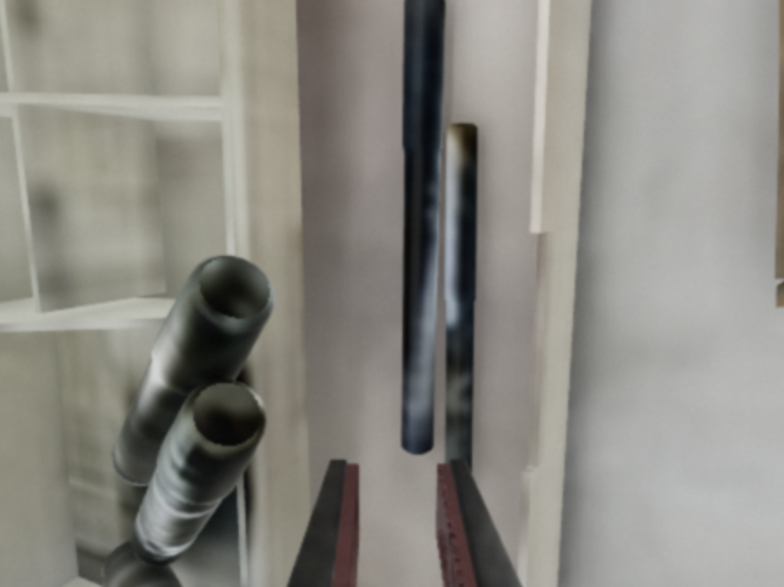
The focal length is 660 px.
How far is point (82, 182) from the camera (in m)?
0.167
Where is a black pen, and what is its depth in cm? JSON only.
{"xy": [413, 413], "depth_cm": 18.8}
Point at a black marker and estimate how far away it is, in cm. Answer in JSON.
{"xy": [211, 340], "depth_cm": 12.3}
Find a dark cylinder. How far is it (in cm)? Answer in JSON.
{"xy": [206, 476], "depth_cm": 13.3}
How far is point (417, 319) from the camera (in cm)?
18.2
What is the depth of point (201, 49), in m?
0.172
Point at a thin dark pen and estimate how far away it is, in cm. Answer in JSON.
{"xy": [457, 378], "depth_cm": 18.1}
